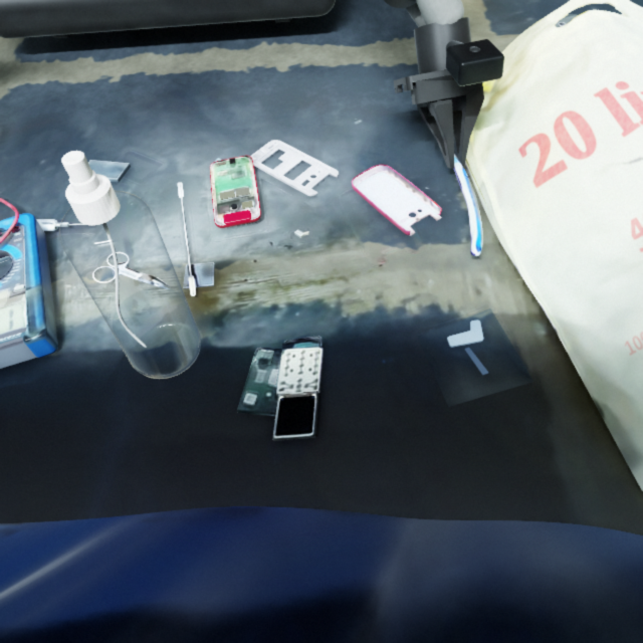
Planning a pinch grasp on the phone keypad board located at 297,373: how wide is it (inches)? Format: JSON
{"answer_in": 1.5}
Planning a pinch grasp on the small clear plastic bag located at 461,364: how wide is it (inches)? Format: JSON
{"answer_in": 3.0}
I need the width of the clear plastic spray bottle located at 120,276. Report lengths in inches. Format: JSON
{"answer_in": 2.6}
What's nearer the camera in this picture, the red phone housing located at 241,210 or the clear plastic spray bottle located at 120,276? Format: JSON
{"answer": "clear plastic spray bottle"}
